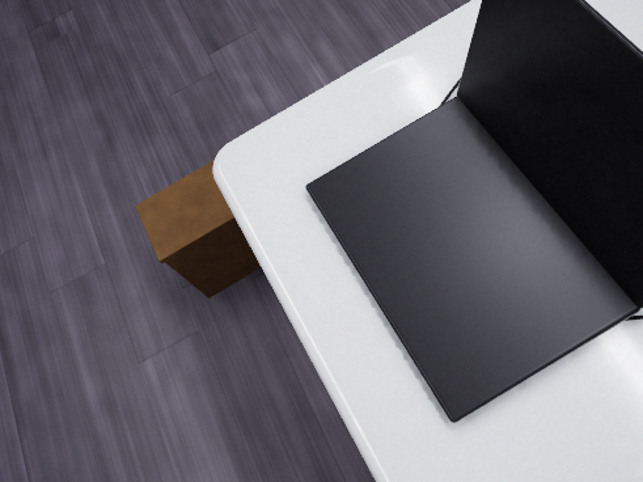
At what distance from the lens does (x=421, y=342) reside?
0.729 metres

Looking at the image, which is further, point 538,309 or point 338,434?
point 338,434

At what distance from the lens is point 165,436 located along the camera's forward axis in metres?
1.552

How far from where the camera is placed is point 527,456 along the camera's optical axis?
67.2 cm

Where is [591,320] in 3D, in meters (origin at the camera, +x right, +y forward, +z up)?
(0.316, 0.696, -0.093)

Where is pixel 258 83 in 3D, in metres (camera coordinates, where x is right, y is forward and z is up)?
(-0.207, 1.965, 0.518)

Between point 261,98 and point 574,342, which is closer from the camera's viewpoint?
point 574,342

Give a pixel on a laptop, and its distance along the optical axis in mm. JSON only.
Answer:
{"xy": [464, 259], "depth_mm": 759}

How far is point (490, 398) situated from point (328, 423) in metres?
0.851

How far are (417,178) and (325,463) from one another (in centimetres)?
88.4

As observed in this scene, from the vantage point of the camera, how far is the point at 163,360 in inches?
64.58

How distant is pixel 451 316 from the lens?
734 mm

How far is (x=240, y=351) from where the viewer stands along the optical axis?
63.04 inches

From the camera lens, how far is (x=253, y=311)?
1641 millimetres

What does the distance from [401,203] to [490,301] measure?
0.584 ft

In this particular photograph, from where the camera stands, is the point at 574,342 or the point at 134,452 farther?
the point at 134,452

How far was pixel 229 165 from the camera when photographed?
92.2 centimetres

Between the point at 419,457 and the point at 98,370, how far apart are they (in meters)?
1.227
